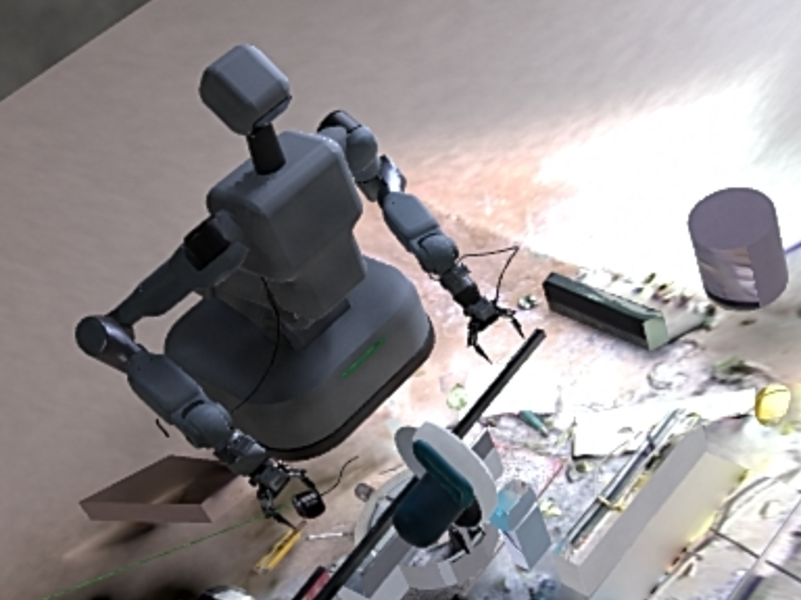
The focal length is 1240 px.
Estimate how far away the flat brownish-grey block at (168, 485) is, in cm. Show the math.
Physical size ≈ 18.2 cm
Endpoints: (168, 454), (168, 522)
Size in pixels = 522 - 454 = 68 px
Depth = focal length × physical size / size in pixels = 1240 × 18.2 / 68 = 331.9 cm
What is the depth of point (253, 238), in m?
2.691
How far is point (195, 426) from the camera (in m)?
2.602
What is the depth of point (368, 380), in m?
3.142
